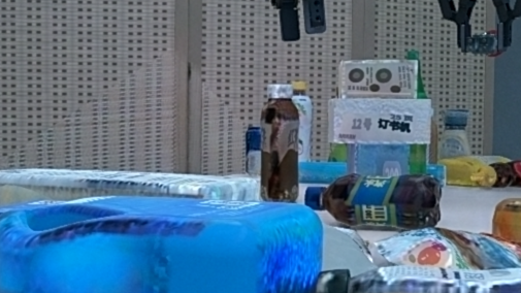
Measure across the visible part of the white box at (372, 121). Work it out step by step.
Real size ≈ 13.5 cm
Edge pixels: (328, 121), (430, 121)
Size in pixels = 430 - 328 = 102 px
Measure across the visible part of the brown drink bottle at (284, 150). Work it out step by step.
Real size ≈ 5.8 cm
Edge pixels: (261, 150), (298, 150)
Size in pixels = 298 - 261 = 37 px
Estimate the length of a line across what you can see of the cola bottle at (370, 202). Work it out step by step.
Real size ≈ 14.2 cm
Edge pixels: (319, 202), (439, 202)
Size in pixels = 439 - 319 = 120 px
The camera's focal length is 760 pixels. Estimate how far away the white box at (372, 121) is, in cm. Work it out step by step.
Depth = focal length · real size / size in pixels = 760 · 13.5 / 102 = 100.6 cm
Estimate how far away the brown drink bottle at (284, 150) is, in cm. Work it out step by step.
Depth = focal length · real size / size in pixels = 760 · 5.8 / 37 = 119.1 cm
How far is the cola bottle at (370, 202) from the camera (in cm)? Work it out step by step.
Depth = focal length · real size / size in pixels = 760 · 14.2 / 120 = 89.9 cm
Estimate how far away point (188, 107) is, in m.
1.926
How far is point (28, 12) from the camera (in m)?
1.887
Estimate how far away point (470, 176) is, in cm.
143.8
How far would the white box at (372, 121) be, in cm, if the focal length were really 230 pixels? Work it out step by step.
Depth = focal length · real size / size in pixels = 230 · 13.5 / 102 = 30.4 cm
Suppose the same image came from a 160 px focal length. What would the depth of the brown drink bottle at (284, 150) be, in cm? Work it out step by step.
Depth = focal length · real size / size in pixels = 160 · 5.8 / 37 = 25.1 cm
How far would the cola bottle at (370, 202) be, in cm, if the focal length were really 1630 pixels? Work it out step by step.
Depth = focal length · real size / size in pixels = 1630 · 14.2 / 120 = 192.9 cm
